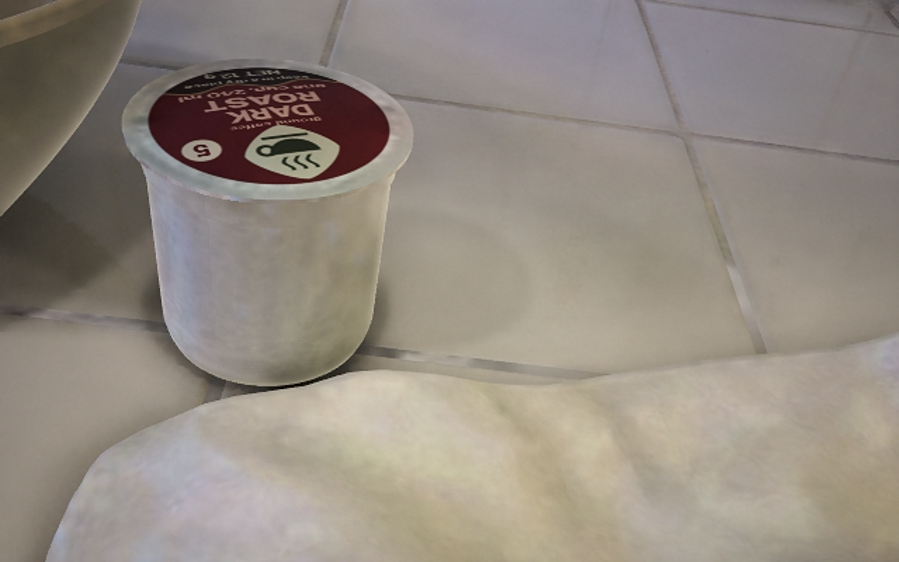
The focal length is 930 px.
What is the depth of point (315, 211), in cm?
14.9
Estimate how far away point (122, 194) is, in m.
0.22
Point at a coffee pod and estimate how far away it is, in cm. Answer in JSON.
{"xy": [304, 214], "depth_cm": 14.8}
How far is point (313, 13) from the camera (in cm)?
31.6
